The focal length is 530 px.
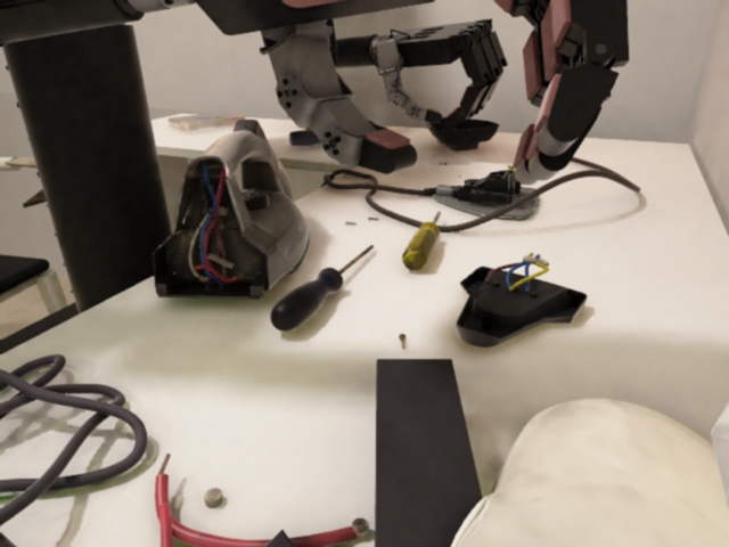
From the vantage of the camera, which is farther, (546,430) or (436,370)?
(436,370)

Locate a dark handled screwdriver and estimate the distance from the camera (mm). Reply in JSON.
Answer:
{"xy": [286, 313], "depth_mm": 393}

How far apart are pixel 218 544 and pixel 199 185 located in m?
0.304

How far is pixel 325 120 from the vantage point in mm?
334

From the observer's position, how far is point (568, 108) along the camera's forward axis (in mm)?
205

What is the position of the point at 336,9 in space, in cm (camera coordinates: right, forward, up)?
(-1.6, 30.6, 15.3)

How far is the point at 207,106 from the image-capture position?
5.231 ft

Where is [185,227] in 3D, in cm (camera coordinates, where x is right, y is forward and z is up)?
(-15.6, 45.9, 4.0)

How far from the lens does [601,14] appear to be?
0.201 m

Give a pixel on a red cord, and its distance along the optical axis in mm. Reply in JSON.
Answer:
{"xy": [195, 537], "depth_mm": 237}

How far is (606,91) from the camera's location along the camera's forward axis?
0.202 metres

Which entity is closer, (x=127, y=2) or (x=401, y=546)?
(x=401, y=546)

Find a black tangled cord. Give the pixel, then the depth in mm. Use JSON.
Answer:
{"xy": [55, 483], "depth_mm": 265}

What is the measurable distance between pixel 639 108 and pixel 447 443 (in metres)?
1.100

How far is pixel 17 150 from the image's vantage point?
6.875ft

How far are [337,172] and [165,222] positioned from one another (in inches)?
11.41

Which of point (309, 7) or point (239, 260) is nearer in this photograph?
point (309, 7)

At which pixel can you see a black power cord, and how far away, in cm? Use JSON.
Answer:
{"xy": [624, 181], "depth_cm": 64.4}

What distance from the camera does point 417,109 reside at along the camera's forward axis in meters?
0.841

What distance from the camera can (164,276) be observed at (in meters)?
0.456

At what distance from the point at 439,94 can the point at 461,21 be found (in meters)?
0.165
